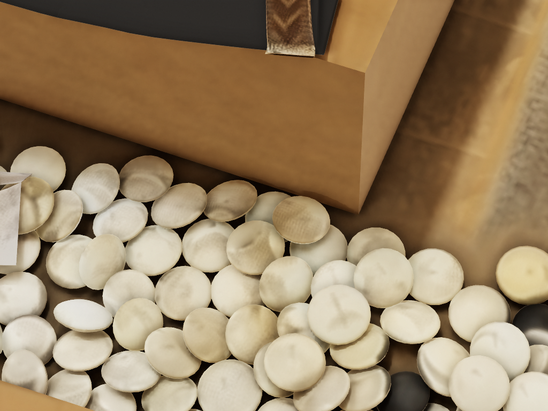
The real-world distance between the point at (x=492, y=121) and the point at (x=217, y=176) is approximately 22.8cm.
Along the camera's viewing axis, the point at (x=445, y=105) is 107.2cm out.
The point at (x=108, y=239) and the point at (x=254, y=276) are 11.5cm apart.
The point at (x=320, y=410) appears at a camera distance of 94.1cm.
From the look of it, the point at (x=217, y=176) is 105.5cm from the camera.
In this image, the depth of the point at (x=492, y=121) is roughly 106.4cm.
